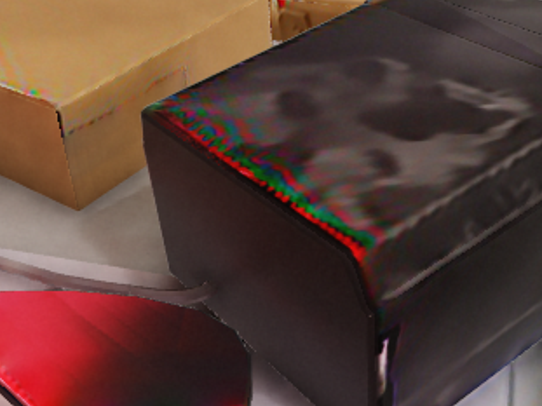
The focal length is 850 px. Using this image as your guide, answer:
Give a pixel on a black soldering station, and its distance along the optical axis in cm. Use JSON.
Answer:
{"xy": [485, 196], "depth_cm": 24.0}

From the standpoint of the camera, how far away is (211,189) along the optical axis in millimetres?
263

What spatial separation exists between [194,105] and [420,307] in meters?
0.099

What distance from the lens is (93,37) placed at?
15.55 inches

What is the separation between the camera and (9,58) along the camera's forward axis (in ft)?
1.241

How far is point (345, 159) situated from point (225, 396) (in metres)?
0.075

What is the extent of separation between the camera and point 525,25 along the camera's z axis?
0.300m

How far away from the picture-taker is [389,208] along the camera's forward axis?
0.230 m

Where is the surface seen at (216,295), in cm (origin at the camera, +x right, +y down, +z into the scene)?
(-2.0, 3.2, 30.1)

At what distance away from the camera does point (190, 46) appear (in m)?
0.401

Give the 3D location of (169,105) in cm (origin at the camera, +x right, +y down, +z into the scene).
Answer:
(-3.4, -3.3, 28.0)

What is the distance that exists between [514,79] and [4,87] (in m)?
0.206

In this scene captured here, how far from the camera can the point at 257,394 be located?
28.3cm

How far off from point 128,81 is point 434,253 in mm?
187

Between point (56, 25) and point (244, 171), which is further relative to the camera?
point (56, 25)

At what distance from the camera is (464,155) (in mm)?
246
